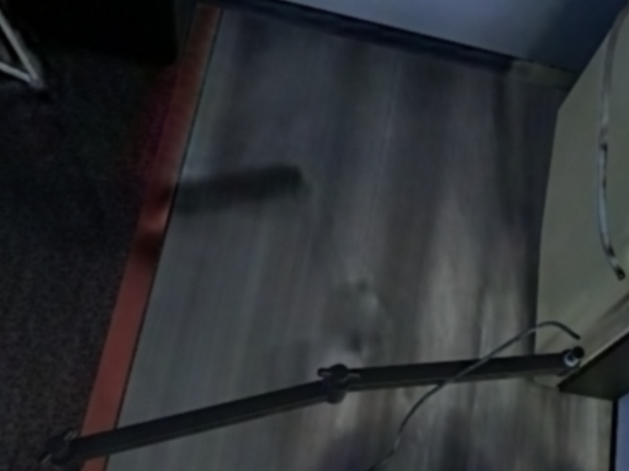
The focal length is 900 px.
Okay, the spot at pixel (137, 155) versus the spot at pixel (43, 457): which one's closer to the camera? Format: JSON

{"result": "spot at pixel (43, 457)"}

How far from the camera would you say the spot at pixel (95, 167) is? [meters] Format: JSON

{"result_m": 2.39}

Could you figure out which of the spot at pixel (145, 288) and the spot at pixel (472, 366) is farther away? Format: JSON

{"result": "spot at pixel (145, 288)"}

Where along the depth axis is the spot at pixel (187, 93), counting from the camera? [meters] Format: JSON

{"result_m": 2.50}

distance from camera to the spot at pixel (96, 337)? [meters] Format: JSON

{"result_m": 2.22}

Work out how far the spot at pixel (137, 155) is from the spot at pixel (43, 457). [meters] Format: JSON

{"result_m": 1.60}

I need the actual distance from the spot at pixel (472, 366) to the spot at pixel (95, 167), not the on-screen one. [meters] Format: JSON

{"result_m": 1.64}

